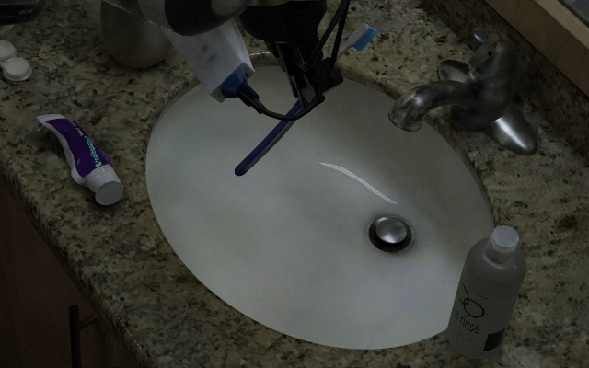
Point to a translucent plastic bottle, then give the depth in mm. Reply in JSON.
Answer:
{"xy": [493, 311], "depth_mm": 1315}

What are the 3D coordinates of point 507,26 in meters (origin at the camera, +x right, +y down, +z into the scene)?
(0.239, -0.177, 1.585)

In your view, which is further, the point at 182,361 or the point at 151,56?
the point at 151,56

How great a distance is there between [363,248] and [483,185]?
0.616 feet

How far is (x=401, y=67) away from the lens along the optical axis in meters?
1.634

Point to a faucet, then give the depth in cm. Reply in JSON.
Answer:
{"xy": [490, 70], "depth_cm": 152.4}

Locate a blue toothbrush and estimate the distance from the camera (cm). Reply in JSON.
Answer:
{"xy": [269, 143], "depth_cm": 128.0}

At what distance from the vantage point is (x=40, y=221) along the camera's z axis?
4.765ft

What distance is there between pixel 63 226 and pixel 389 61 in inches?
17.32

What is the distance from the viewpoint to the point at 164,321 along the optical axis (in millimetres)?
1377

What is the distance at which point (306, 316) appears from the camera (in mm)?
1551

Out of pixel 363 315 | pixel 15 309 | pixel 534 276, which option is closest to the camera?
pixel 534 276

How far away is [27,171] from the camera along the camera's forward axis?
1487mm

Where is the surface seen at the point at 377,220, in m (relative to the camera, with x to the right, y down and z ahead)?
(0.099, 0.043, 1.682)

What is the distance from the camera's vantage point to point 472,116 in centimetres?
156.8

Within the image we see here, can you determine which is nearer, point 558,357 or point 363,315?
point 558,357

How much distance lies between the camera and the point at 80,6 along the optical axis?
165.7 centimetres

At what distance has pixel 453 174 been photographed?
1.629 metres

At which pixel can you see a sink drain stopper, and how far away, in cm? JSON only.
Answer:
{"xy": [385, 229], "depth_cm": 166.0}

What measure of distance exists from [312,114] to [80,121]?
0.994ft

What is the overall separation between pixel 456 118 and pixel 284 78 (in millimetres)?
221
